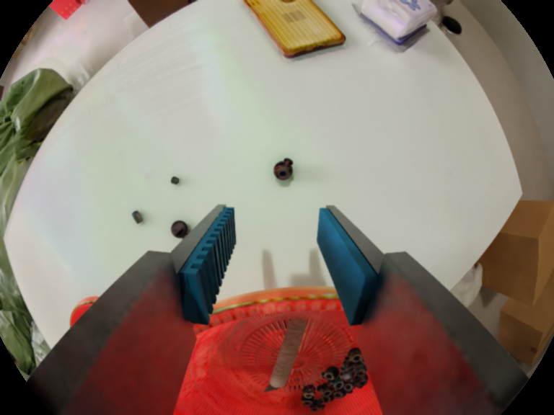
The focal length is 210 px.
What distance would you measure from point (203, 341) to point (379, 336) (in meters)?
0.174

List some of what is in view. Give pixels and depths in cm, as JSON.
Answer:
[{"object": "yellow phone", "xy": [298, 21], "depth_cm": 16.7}, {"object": "wrapped trimming knife", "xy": [296, 331], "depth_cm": 16.7}]

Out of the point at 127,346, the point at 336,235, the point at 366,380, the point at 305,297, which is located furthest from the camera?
the point at 366,380

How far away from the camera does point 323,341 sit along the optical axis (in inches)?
7.21

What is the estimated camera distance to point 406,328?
0.026m

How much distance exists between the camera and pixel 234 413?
155mm

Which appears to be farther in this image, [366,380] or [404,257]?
[366,380]

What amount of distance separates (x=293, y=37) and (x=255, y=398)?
1.355 ft

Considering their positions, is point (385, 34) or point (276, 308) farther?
point (385, 34)

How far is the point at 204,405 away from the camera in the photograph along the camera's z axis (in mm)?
141

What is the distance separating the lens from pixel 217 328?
0.164 metres

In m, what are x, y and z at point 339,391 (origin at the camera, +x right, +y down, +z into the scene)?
(0.071, 0.210, 0.168)

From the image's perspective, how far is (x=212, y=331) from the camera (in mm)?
156

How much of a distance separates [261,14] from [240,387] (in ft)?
1.416

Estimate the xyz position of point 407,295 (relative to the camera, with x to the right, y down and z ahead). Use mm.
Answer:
(21, 14, 27)

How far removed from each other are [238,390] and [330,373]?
0.365ft

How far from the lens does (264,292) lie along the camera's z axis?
10.5 cm

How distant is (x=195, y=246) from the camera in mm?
50
